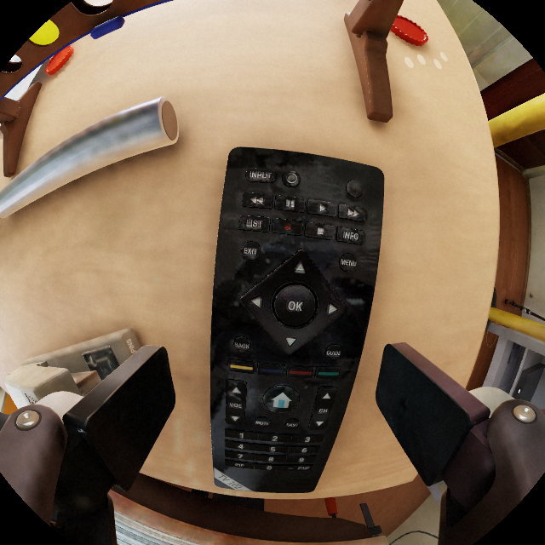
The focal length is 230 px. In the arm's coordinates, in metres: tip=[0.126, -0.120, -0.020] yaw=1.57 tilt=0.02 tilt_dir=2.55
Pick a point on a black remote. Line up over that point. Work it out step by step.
Black remote: pixel (308, 348)
Where the gripper would land: (275, 358)
Error right in the picture ≈ 0.011 m
Error up in the picture ≈ 0.003 m
Picture right, in the arm's axes = (cos(yaw), sin(yaw)) = (cos(1.57), sin(1.57)) = (0.001, 1.000)
Picture up, in the arm's axes = (-sin(yaw), cos(yaw)) = (-1.000, 0.001)
Move = error right · picture right + error up · picture up = 0.011 · (0.001, 1.000) + 0.003 · (-1.000, 0.001) = (-0.003, 0.011) m
Target = tip + move = (0.126, -0.120) + (-0.003, 0.011) = (0.123, -0.109) m
Length of the move = √((-0.003)² + 0.011²) = 0.011 m
Lined up before moving (within 0.02 m)? 0.011 < 0.02, so yes
